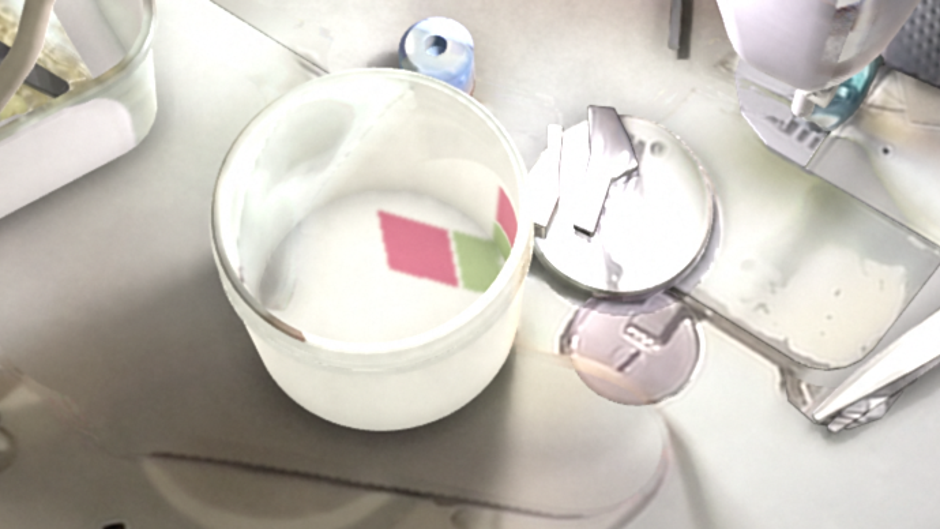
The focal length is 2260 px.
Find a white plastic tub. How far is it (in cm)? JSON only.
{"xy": [417, 195], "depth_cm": 75.3}
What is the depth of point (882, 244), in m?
0.74
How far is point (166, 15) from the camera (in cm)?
78.6
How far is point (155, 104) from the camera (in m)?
0.77
